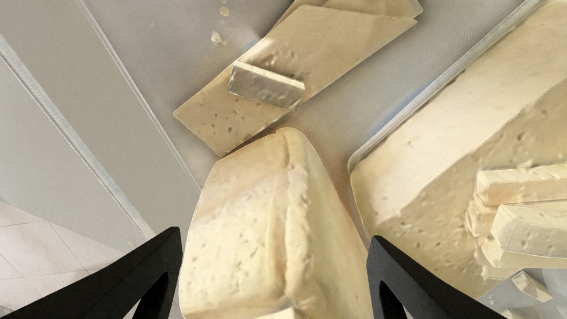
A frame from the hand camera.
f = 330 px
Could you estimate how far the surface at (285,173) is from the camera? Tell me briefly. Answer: Around 7.7 inches.
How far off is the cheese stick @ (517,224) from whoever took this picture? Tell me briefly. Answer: That's 6.1 inches.
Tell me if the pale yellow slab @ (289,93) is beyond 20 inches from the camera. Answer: No
